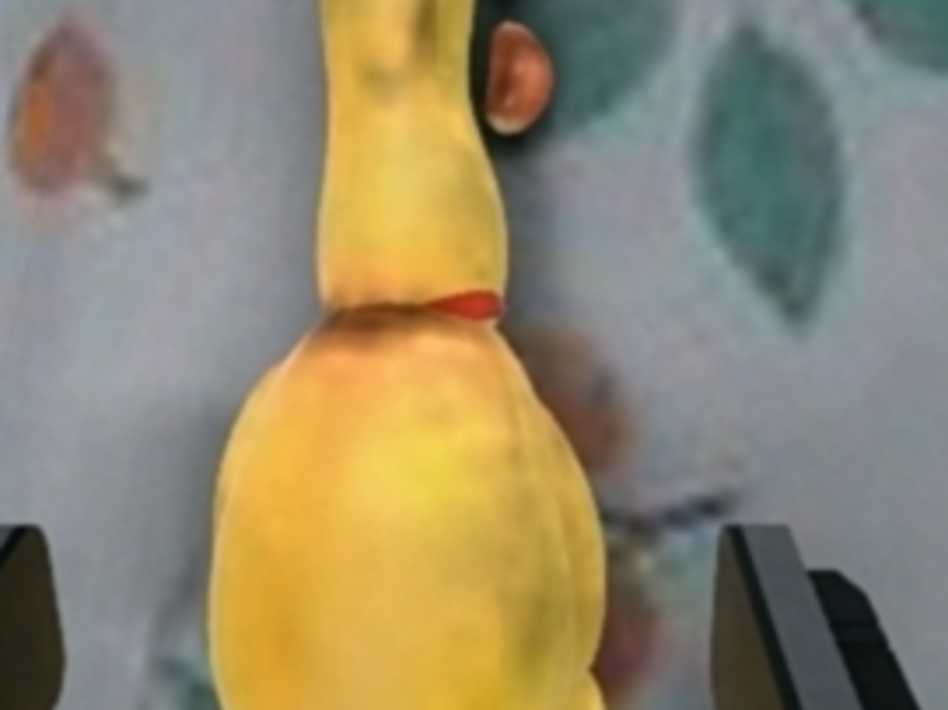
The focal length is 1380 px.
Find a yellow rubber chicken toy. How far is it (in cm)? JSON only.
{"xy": [435, 522], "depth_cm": 14.9}
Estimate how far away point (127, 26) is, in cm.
18.2
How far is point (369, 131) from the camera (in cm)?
16.2
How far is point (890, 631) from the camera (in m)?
0.185
